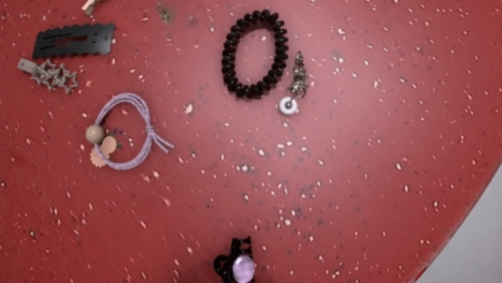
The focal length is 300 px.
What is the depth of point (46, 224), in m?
0.21
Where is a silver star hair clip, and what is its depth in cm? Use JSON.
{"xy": [25, 67], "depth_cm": 19.5}
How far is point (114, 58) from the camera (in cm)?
20.3
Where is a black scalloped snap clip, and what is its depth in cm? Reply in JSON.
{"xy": [97, 29], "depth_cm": 19.7}
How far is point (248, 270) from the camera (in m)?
0.19
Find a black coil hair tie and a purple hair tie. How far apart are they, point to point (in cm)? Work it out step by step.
Black coil hair tie: pixel (226, 67), depth ≈ 19.4 cm
Purple hair tie: pixel (93, 131), depth ≈ 19.1 cm
Offset in the image plane ≈ 10.5 cm
Depth offset = 19.4 − 19.1 = 0.3 cm
Straight-line distance = √(offset in the image plane² + depth offset²) = √(10.5² + 0.3²) = 10.5 cm
